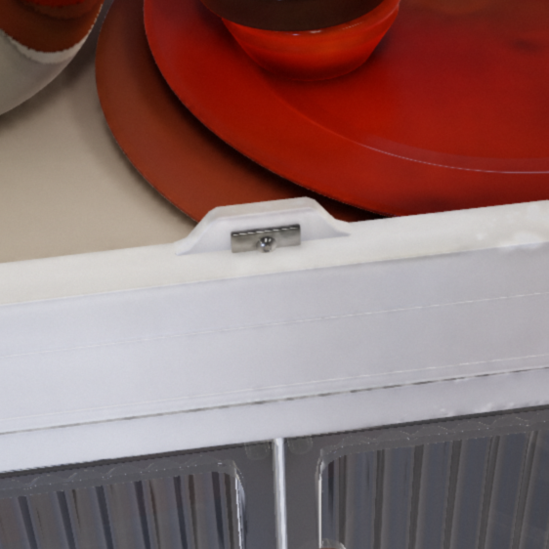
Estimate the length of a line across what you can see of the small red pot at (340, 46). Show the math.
Physical size ≈ 5.4 cm
Opposite edges: (250, 55), (397, 12)
Apparent size = √((397 − 250)² + (55 − 12)²) = 153 px
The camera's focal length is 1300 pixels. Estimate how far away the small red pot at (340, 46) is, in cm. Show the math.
Depth = focal length × physical size ÷ apparent size = 1300 × 5.4 ÷ 153 = 45.9 cm
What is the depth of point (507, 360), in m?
0.362
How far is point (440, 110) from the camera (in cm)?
44.5
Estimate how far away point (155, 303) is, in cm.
33.7
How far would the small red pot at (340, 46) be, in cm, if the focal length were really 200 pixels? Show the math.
Depth = focal length × physical size ÷ apparent size = 200 × 5.4 ÷ 153 = 7.1 cm
